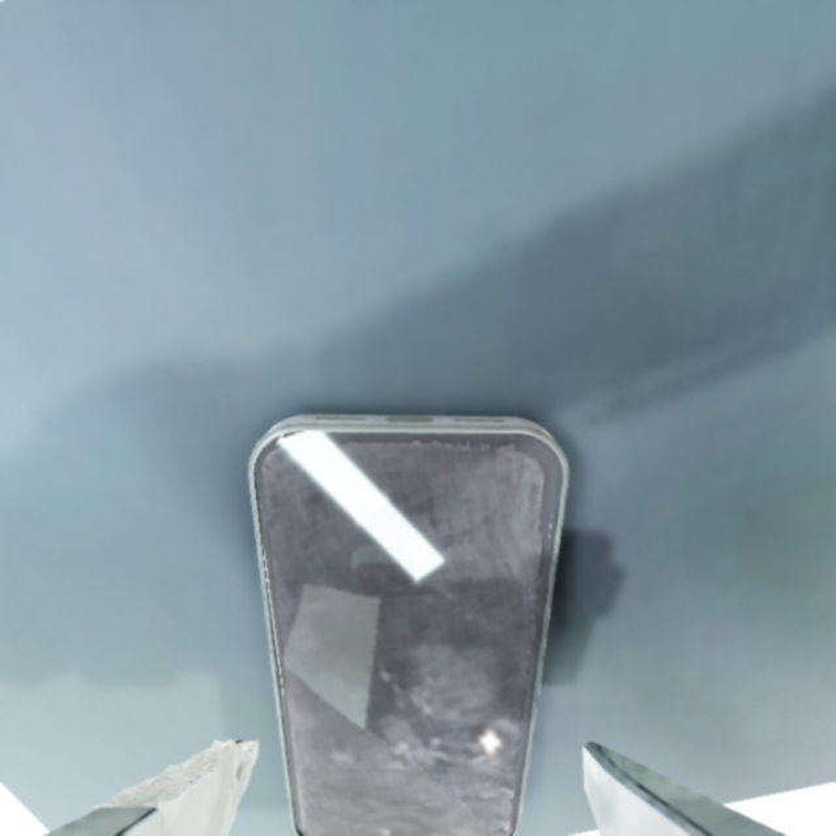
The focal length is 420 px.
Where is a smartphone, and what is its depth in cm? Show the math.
Position in the image: (406, 704)
Edge pixels: (266, 625), (548, 625)
Apparent size = 548 − 266 = 282 px
Real size ≈ 8.1 cm
Depth = focal length × real size ÷ apparent size = 420 × 8.1 ÷ 282 = 12.1 cm
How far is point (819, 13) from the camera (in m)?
0.084
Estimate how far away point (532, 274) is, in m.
0.099
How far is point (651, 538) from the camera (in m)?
0.124
